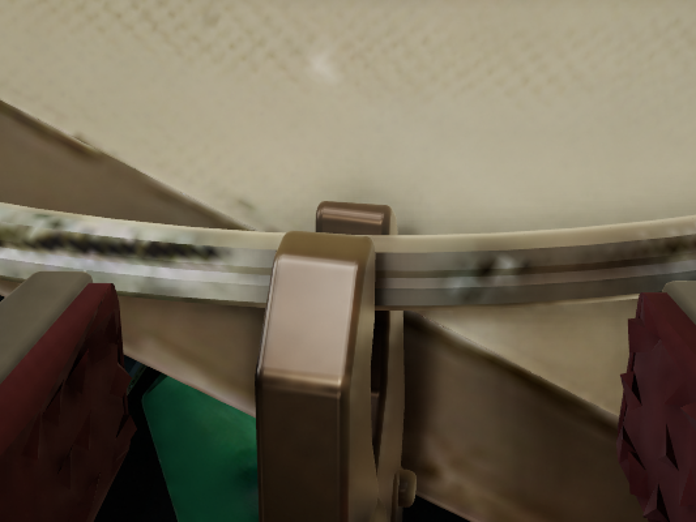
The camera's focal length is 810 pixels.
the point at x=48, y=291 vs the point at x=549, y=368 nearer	point at x=48, y=291
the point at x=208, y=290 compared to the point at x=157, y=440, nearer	point at x=208, y=290
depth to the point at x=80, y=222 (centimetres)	8.9
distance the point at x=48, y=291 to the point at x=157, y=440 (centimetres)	62.3
